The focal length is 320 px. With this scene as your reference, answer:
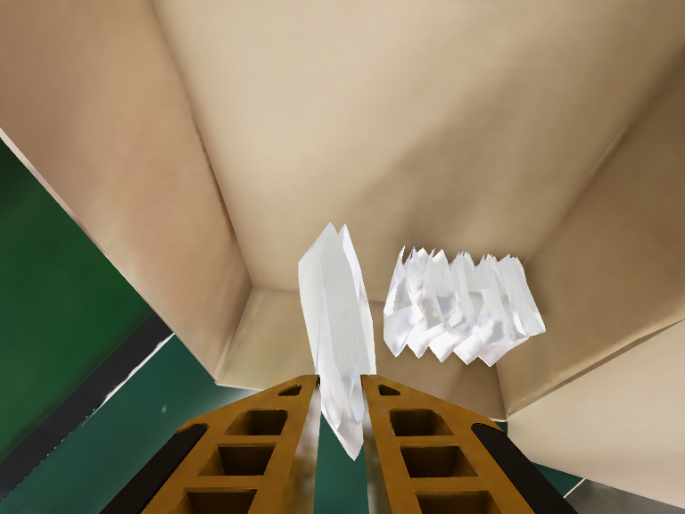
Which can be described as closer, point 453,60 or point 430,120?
point 453,60

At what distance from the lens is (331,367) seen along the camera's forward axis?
0.091 meters

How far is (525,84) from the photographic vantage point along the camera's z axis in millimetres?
166

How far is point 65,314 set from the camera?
1.220 ft

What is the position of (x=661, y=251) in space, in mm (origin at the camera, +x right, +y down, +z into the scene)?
(148, -3, 147)

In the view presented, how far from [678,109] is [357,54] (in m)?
0.153

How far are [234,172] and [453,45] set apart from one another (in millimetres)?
161

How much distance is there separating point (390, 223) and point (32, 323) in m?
0.435

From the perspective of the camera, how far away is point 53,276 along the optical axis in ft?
1.226

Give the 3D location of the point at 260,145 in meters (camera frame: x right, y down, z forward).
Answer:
(-0.055, -0.075, 0.214)

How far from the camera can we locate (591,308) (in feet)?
0.612

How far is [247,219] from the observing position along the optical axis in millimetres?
270

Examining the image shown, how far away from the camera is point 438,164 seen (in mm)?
208

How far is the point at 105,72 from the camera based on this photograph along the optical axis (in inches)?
5.36

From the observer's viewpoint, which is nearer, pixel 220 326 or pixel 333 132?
pixel 333 132

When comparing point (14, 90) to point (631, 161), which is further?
point (631, 161)

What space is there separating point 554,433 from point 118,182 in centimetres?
35.2

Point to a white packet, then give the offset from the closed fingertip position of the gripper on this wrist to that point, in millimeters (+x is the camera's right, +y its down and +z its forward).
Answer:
[336,273], offset (-1, -33, 21)
